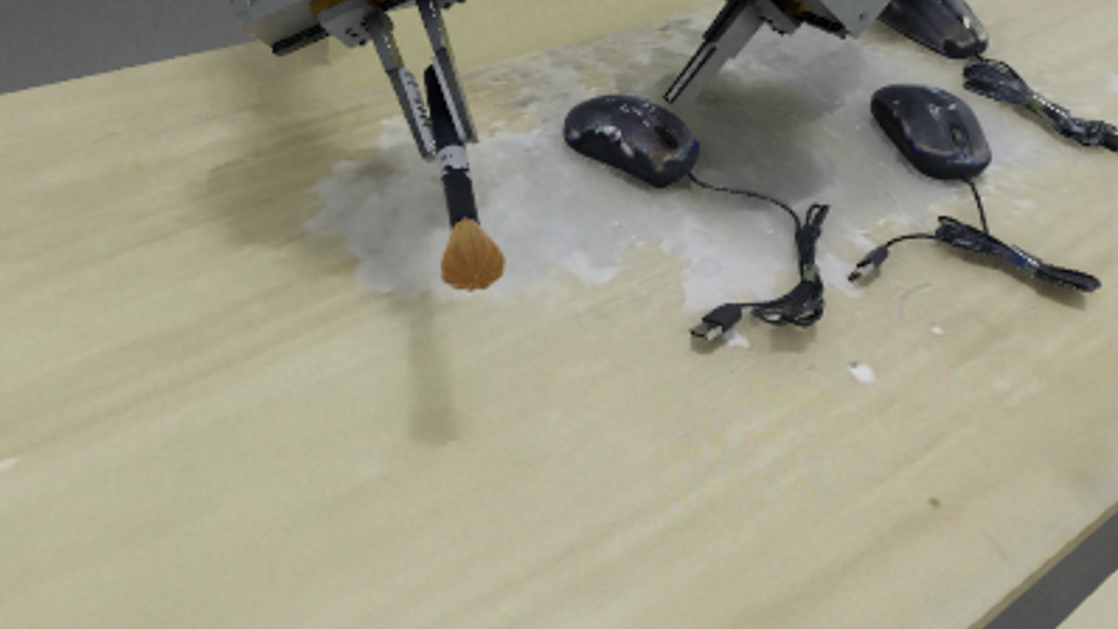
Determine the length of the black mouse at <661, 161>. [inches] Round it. 4 inches
